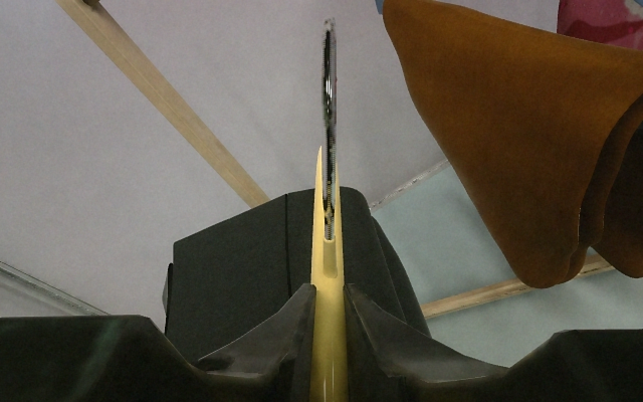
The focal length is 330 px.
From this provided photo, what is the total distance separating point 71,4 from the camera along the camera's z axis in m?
0.230

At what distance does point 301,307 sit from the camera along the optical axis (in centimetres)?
9.0

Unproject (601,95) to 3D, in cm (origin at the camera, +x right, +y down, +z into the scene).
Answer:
(14.5, -5.4, 17.3)

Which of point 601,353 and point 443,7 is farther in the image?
point 443,7

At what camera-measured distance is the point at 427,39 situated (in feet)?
0.977

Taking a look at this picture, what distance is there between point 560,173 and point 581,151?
0.087 feet

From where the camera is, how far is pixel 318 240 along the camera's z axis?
0.132 metres

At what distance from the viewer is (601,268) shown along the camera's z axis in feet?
1.490

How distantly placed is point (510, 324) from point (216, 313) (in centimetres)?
44.0

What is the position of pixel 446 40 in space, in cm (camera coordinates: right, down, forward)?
(10.4, -13.4, 27.9)

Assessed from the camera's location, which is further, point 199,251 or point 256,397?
point 199,251

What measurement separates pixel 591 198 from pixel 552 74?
0.279 feet

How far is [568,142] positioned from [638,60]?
0.048m

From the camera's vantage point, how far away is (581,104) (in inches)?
7.19

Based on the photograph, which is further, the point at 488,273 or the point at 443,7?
the point at 488,273

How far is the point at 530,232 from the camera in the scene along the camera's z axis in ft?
0.965

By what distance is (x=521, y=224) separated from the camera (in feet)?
0.980
